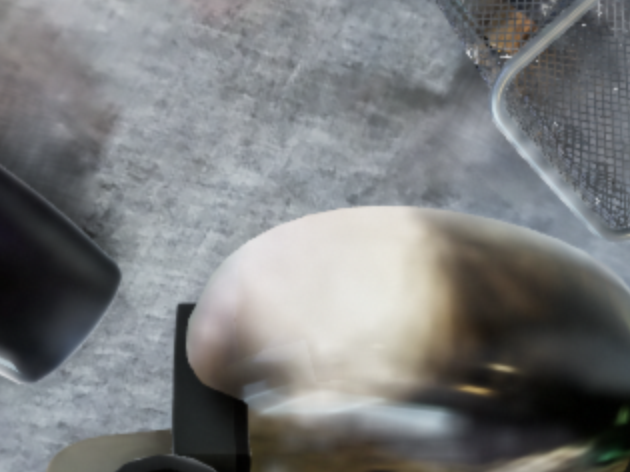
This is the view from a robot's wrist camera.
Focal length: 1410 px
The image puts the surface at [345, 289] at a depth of 13 cm.
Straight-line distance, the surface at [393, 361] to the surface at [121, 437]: 3 cm.
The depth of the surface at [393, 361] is 13 cm.
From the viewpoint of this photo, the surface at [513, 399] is 14 cm away.
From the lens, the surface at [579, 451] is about 15 cm away.
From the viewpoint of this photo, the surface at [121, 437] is 14 cm away.
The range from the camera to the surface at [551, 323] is 14 cm.
